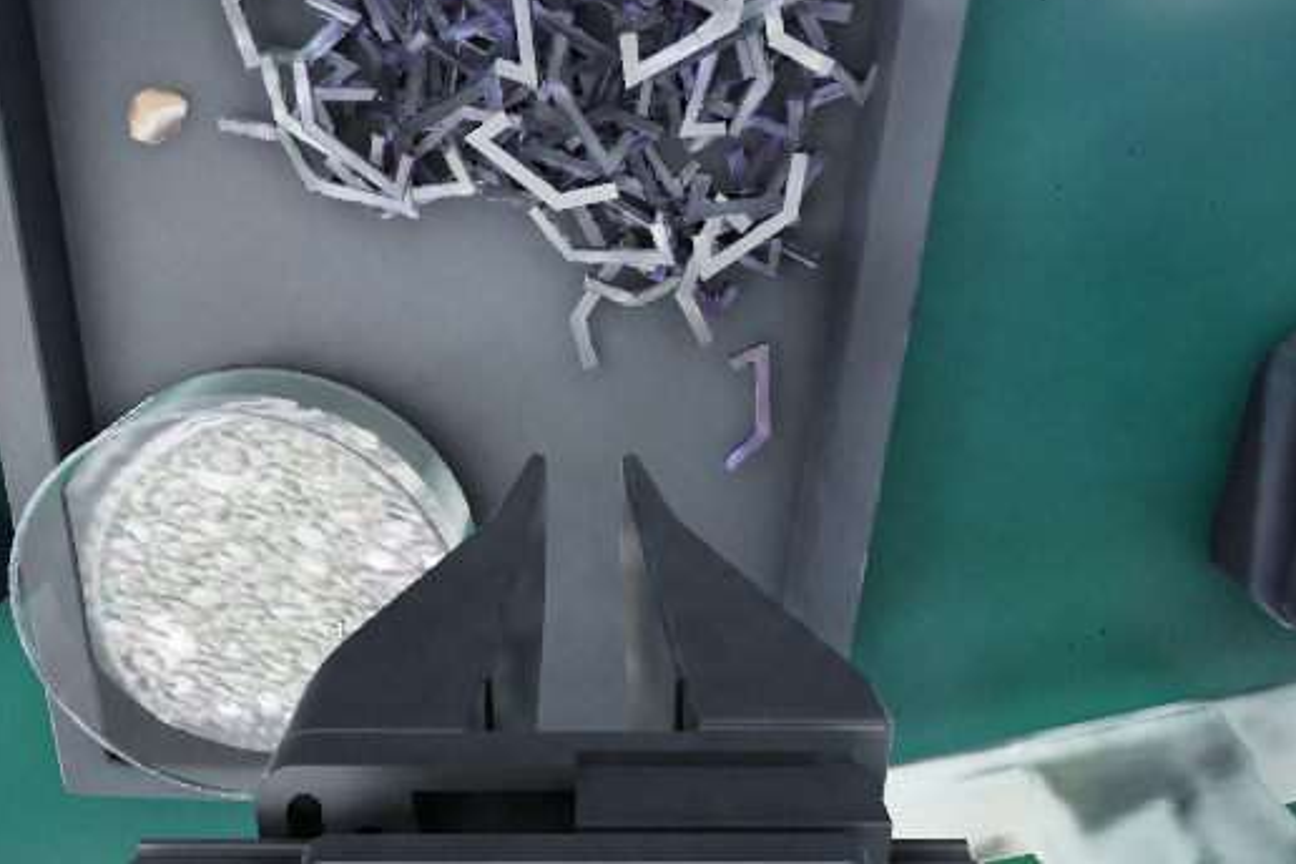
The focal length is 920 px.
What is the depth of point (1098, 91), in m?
0.225
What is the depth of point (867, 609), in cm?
27.9
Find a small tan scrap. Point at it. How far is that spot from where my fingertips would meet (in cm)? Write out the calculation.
Where the fingertips would meet: pixel (583, 484), depth: about 17.0 cm
Small tan scrap: pixel (156, 116), depth: about 21.2 cm
Ahead = object depth - fingertip depth = 21.2 - 17.0 = 4.2 cm
Right of the fingertips: about -9.9 cm
Down from the fingertips: about -8.2 cm
Distance = sqrt(ahead^2 + right^2 + down^2) = sqrt(4.2^2 + (-9.9)^2 + (-8.2)^2) = 13.5 cm
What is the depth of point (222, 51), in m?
0.209
